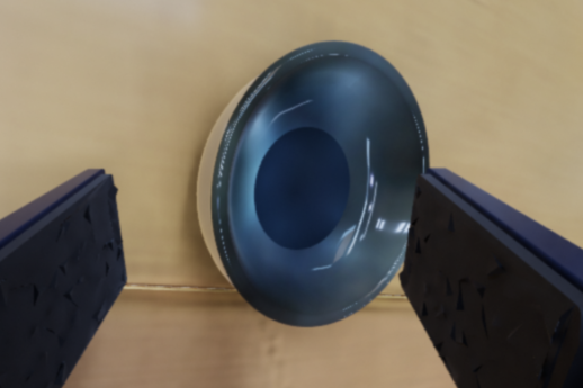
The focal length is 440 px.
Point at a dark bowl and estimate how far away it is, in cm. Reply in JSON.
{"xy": [326, 138], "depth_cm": 16.0}
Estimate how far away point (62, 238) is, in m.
0.07
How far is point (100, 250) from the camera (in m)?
0.08
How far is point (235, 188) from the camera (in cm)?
14.2
